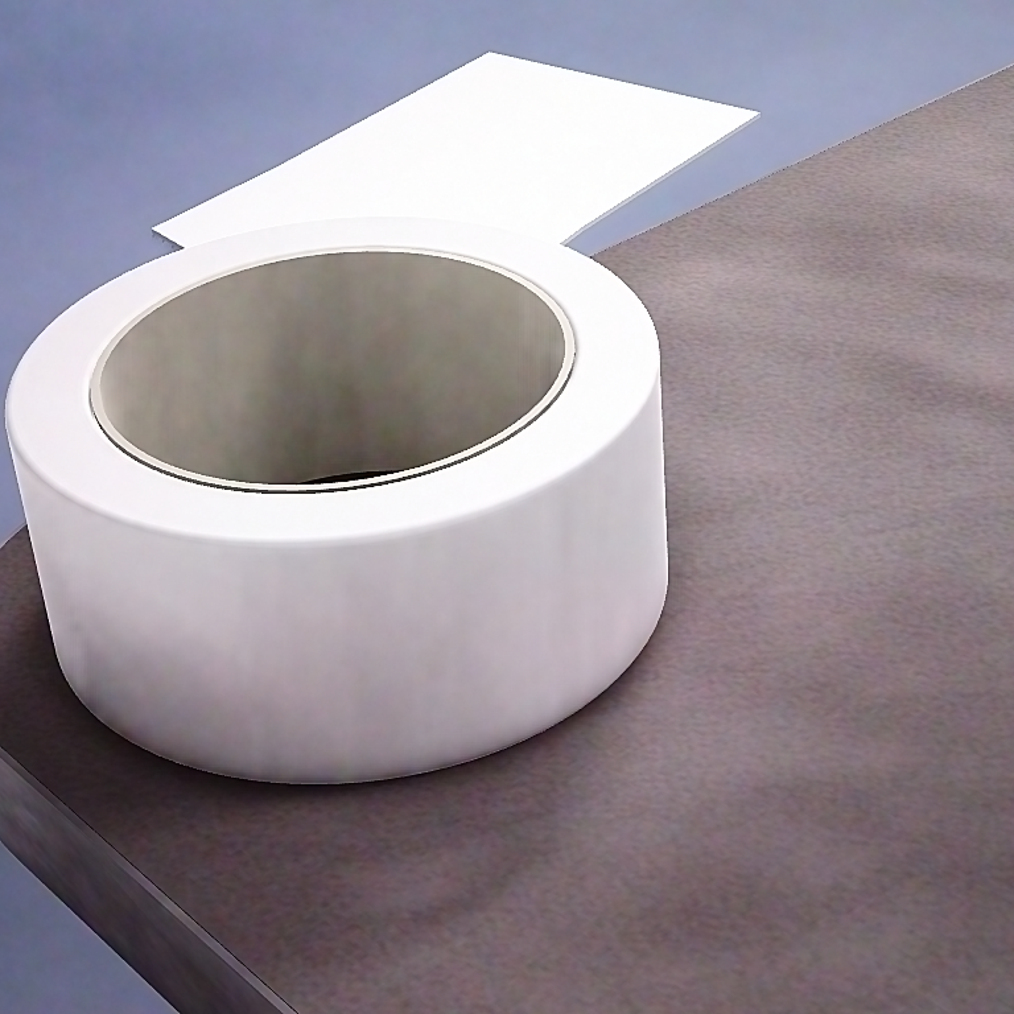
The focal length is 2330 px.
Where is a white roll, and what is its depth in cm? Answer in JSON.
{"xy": [520, 349], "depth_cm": 41.4}
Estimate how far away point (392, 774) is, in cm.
36.7
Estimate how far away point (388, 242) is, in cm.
42.1
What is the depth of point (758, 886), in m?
0.344
